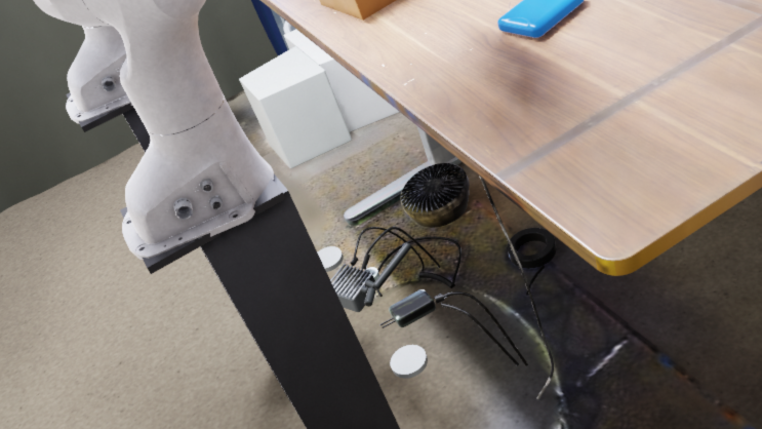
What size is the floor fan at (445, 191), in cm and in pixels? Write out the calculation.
True size ≈ 20.3 cm
Endpoints: (405, 211), (468, 180)
Size in pixels = √((468 - 405)² + (211 - 180)²) = 70 px
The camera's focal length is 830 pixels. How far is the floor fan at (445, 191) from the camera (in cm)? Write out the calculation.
Distance from the camera = focal length · true size / size in pixels = 830 · 20.3 / 70 = 240.7 cm
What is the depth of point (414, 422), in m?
1.88
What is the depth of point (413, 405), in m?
1.92
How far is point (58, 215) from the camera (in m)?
3.01
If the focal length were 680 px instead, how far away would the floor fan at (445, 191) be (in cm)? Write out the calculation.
Distance from the camera = focal length · true size / size in pixels = 680 · 20.3 / 70 = 197.2 cm
